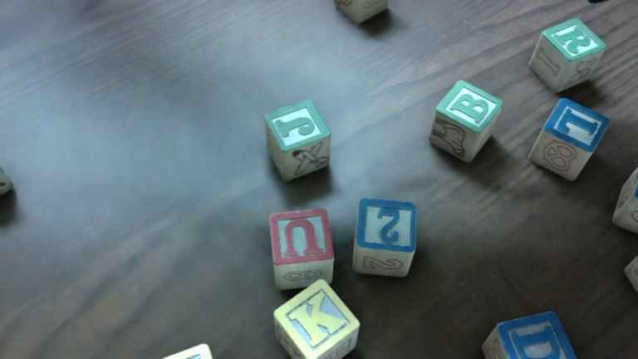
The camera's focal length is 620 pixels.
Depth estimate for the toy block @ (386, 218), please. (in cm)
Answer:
32.0
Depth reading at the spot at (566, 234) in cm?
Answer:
35.0
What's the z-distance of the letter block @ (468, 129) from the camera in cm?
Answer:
35.4
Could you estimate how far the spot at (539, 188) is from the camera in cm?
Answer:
36.7
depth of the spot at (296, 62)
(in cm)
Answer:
42.1
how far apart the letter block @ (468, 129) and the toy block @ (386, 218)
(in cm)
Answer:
7.8
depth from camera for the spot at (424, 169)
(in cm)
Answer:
37.3
